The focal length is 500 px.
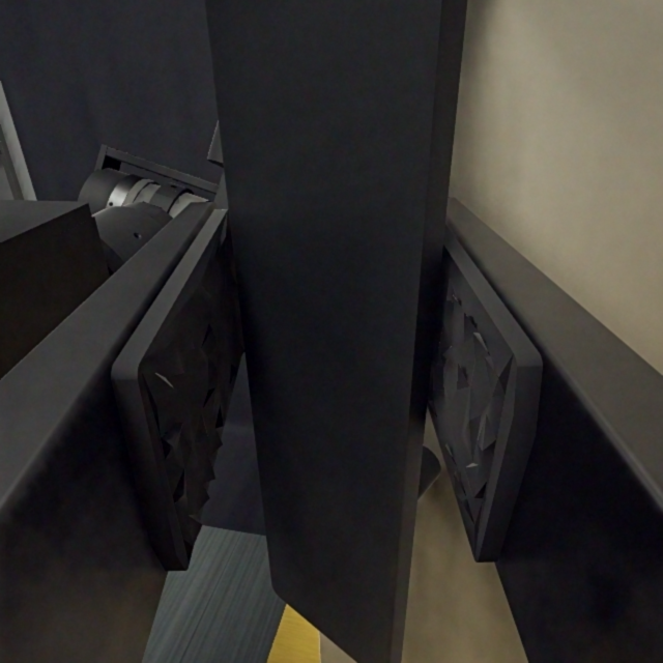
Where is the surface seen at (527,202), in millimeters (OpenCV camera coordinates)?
(30, -20, 76)

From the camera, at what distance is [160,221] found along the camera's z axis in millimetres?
455

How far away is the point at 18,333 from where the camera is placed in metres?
0.22

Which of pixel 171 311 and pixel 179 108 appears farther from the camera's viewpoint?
pixel 179 108

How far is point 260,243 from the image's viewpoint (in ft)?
0.22

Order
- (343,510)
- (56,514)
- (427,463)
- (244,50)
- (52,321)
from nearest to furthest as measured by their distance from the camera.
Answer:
(56,514)
(244,50)
(343,510)
(427,463)
(52,321)

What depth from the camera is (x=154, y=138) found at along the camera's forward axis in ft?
4.73

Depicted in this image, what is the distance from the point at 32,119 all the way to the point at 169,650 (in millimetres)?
1548

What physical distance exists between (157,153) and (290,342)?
156.9cm

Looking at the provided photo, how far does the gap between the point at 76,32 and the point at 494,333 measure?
1.69 meters

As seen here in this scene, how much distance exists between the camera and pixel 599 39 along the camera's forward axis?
2.48 inches

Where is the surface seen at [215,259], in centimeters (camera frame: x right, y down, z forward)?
(-1.4, -0.9, 6.2)

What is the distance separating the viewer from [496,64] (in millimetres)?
72

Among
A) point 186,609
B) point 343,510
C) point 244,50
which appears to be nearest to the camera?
point 244,50

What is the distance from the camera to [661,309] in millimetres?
70

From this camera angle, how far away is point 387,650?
0.09m

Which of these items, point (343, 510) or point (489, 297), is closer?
point (489, 297)

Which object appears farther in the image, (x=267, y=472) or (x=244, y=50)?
(x=267, y=472)

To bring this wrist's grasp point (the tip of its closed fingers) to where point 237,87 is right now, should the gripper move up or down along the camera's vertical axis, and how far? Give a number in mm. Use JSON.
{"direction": "up", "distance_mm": 20}

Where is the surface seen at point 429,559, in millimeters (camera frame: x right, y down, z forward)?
(25, 58, 126)

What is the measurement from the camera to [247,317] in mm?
74

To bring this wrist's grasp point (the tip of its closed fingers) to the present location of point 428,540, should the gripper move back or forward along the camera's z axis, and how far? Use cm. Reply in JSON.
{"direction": "forward", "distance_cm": 4.3}

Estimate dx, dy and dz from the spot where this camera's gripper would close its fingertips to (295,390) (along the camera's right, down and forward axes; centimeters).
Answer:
(-0.4, 1.7, -0.7)

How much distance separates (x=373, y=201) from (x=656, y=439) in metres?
0.03

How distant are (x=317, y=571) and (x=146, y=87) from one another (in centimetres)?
155.7

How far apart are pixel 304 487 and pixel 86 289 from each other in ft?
0.75

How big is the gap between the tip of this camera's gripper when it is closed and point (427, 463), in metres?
0.05
